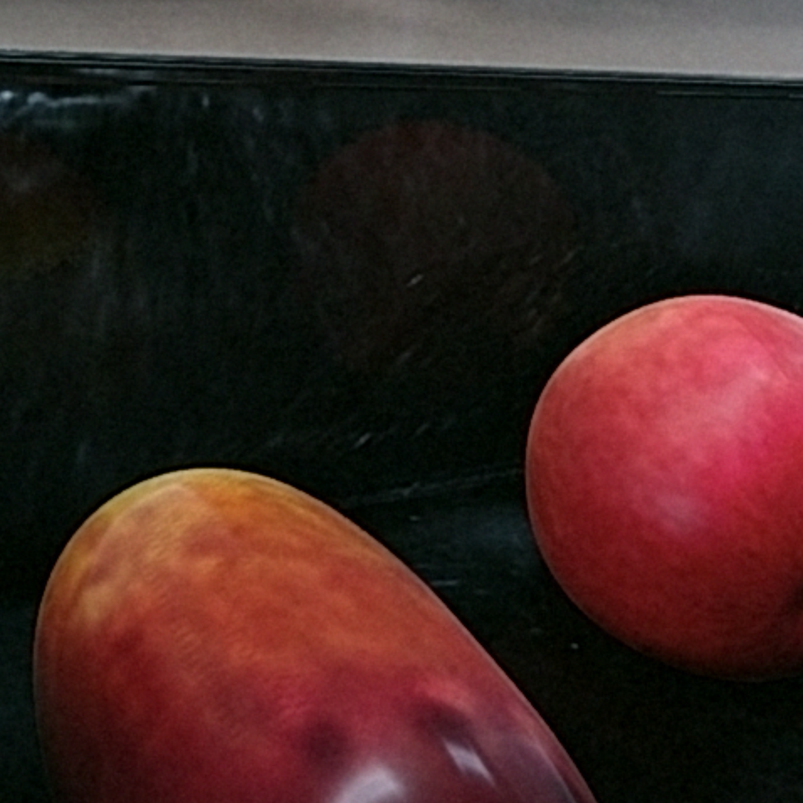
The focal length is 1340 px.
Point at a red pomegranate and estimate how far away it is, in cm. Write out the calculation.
Position in the image: (681, 501)
Edges: (660, 661), (797, 317)
Apparent size = √((797 - 660)² + (661 - 317)²) = 370 px
Real size ≈ 7.0 cm
Distance from the camera = focal length × real size / apparent size = 1340 × 7.0 / 370 = 25.4 cm
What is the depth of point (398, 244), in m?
0.29
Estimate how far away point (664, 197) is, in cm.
32.1
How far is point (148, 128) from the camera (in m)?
0.25
